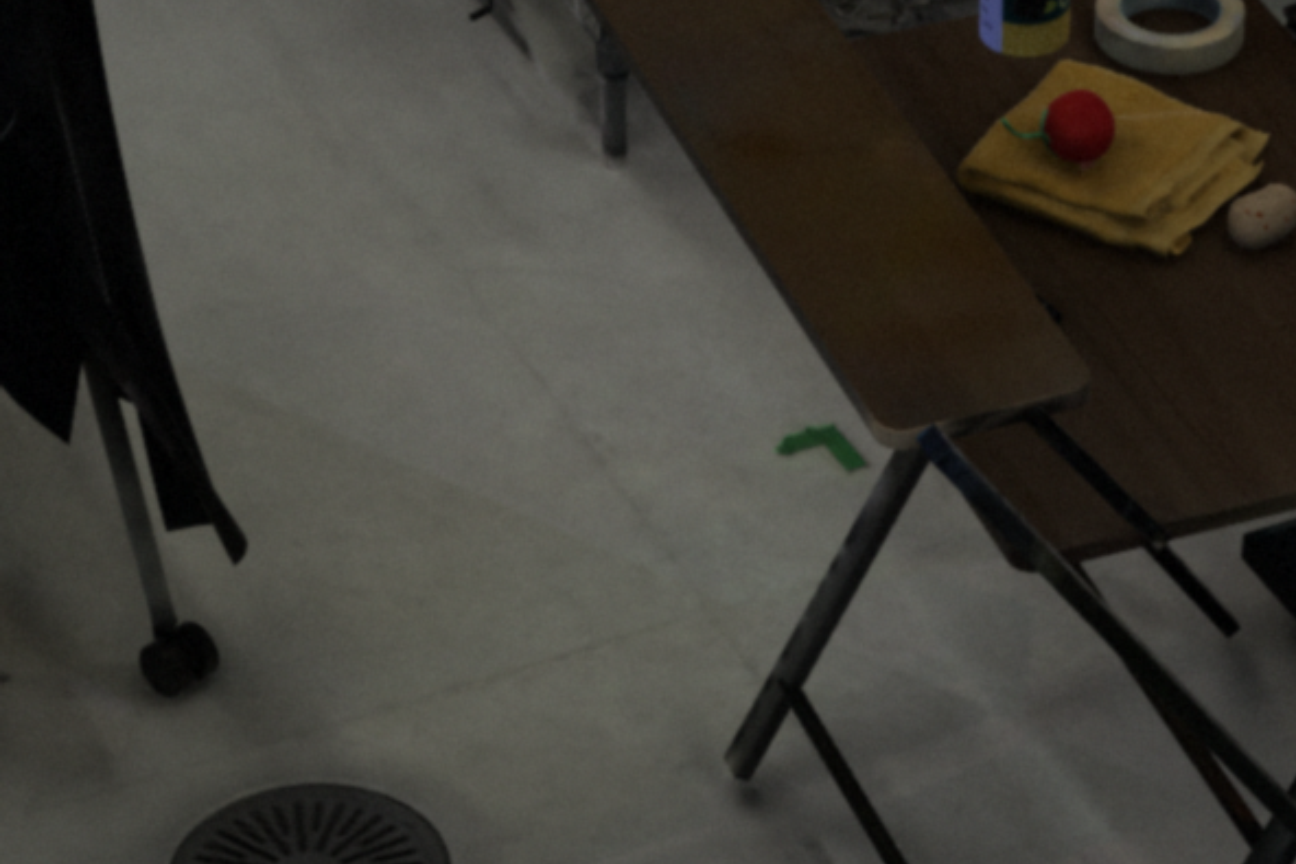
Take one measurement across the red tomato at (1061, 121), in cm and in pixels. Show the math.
Physical size ≈ 4.7 cm
Edges: (1047, 148), (1078, 89)
Size in pixels = √((1078 − 1047)² + (148 − 89)²) = 67 px
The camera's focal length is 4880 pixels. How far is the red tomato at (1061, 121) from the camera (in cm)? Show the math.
Distance from the camera = focal length × physical size ÷ size in pixels = 4880 × 4.7 ÷ 67 = 342.3 cm
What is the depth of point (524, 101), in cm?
493.5
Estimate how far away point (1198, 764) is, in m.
3.542
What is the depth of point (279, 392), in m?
4.531
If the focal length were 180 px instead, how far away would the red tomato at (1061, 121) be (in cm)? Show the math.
Distance from the camera = focal length × physical size ÷ size in pixels = 180 × 4.7 ÷ 67 = 12.6 cm
